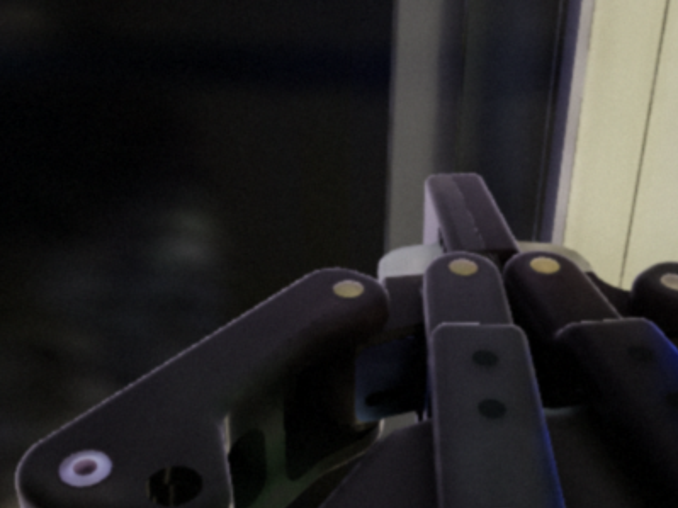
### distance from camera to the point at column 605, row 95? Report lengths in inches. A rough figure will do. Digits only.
6

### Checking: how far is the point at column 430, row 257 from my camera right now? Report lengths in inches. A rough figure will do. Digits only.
6

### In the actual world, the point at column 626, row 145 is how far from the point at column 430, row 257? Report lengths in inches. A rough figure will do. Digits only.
2

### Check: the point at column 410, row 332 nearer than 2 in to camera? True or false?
False.

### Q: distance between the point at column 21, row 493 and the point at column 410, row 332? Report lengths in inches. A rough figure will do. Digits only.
2

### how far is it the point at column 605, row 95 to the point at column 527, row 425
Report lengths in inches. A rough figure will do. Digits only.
4

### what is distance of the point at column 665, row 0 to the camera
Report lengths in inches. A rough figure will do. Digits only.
6

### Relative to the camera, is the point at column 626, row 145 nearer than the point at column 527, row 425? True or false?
False.

